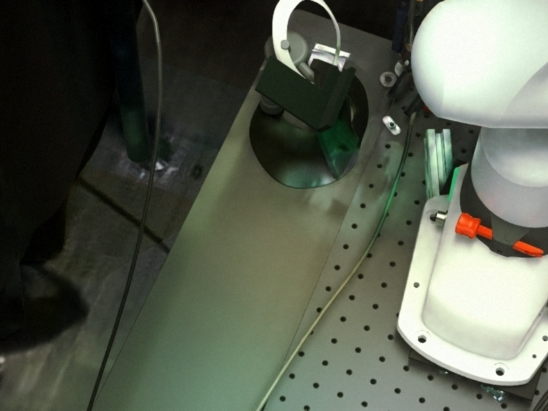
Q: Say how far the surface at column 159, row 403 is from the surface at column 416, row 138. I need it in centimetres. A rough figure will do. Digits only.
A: 39
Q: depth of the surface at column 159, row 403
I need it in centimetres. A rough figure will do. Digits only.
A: 156
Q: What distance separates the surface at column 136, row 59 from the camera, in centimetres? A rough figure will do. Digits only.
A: 236
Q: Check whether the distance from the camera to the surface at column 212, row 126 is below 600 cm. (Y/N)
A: Y
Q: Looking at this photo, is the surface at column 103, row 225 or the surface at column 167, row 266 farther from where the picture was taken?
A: surface at column 103, row 225
